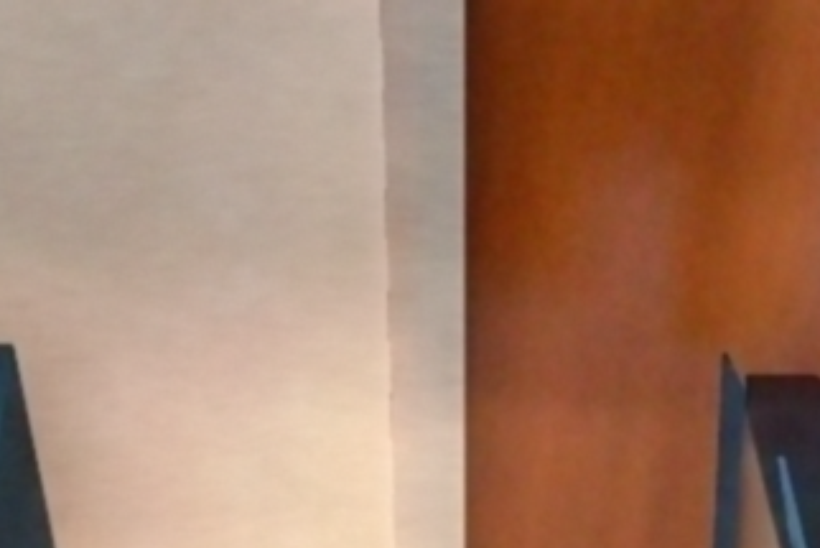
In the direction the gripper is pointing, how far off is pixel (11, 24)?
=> 20 mm
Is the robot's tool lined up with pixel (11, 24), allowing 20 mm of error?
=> No
